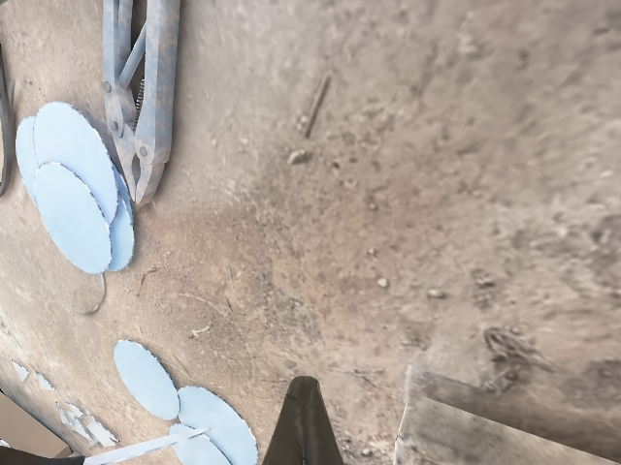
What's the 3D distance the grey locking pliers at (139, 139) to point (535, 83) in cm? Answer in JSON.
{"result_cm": 23.4}
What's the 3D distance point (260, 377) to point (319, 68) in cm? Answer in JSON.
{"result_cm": 24.9}
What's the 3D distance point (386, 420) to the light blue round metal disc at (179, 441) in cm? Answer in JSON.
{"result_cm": 14.3}
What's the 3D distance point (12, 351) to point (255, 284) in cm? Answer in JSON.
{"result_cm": 67.6}
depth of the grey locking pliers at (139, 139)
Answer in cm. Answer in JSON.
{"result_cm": 20.6}
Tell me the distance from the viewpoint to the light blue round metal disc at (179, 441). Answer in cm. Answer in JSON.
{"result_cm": 18.2}
